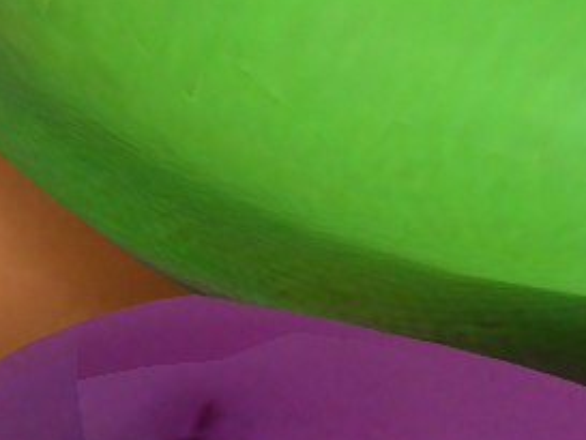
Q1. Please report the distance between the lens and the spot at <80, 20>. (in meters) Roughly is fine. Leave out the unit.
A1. 0.07

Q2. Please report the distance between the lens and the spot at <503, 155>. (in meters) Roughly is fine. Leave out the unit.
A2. 0.07

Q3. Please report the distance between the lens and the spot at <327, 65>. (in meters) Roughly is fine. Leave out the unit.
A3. 0.07

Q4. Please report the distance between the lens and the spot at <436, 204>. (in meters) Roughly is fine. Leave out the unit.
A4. 0.08

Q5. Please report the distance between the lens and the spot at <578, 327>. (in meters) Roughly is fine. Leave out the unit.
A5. 0.10

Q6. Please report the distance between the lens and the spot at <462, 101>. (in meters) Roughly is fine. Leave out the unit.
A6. 0.07

